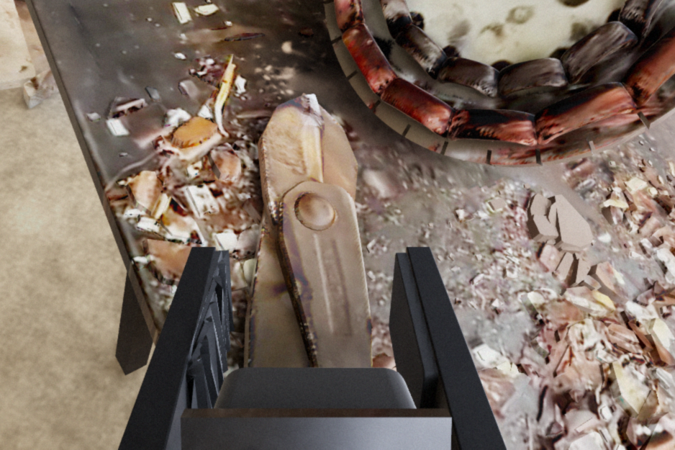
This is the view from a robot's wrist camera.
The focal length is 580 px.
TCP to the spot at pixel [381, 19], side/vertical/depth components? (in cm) right by 2.8 cm, up by 5.3 cm and forward by 10.6 cm
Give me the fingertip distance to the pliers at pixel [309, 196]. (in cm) 4.1 cm
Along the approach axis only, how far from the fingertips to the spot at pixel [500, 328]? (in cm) 3.1 cm
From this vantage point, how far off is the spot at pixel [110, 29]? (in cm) 22.7 cm
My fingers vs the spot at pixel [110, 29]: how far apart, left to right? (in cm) left by 7.9 cm
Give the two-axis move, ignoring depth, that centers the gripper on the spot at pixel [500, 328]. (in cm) right by 7.0 cm and down by 4.2 cm
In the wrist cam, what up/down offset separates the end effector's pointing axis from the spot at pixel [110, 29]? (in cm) up by 4.9 cm
